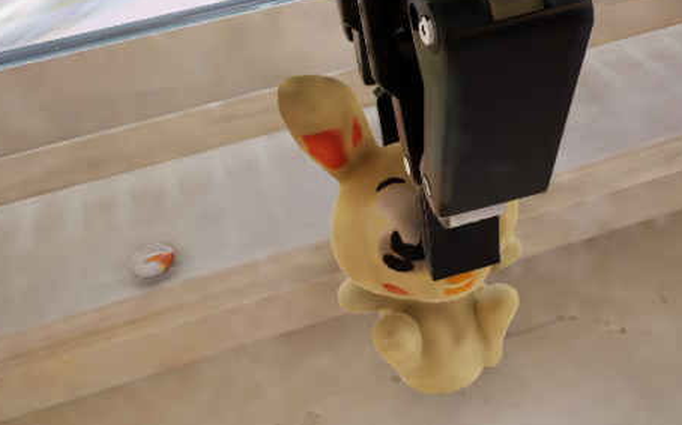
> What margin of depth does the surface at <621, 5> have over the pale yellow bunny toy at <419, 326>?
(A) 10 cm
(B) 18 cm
A
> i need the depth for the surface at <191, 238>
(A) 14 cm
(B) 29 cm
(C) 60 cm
B
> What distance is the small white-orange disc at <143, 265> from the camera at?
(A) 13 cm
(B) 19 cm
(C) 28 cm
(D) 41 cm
C
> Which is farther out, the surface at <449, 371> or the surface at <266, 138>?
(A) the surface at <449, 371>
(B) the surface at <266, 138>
B
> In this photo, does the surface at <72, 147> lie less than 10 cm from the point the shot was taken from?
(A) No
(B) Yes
A
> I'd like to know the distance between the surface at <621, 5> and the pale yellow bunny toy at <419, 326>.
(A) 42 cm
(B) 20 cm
B
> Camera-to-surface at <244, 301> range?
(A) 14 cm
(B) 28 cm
B
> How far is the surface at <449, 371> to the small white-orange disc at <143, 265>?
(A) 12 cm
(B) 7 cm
A
